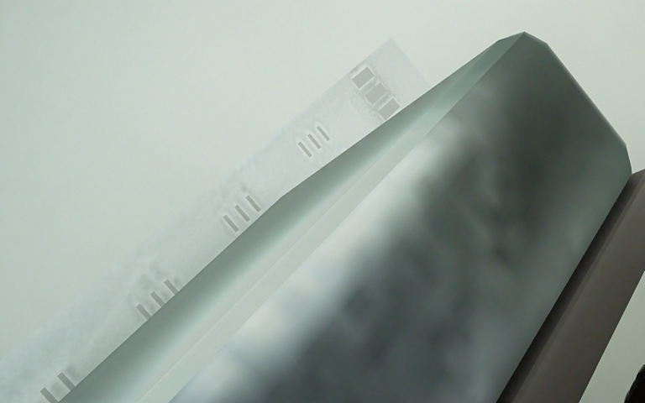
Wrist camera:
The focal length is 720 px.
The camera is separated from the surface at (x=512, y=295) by 134 mm.
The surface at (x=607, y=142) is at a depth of 165 mm.
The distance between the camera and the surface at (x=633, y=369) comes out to 341 mm.
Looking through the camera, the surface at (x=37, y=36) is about 243 mm away.
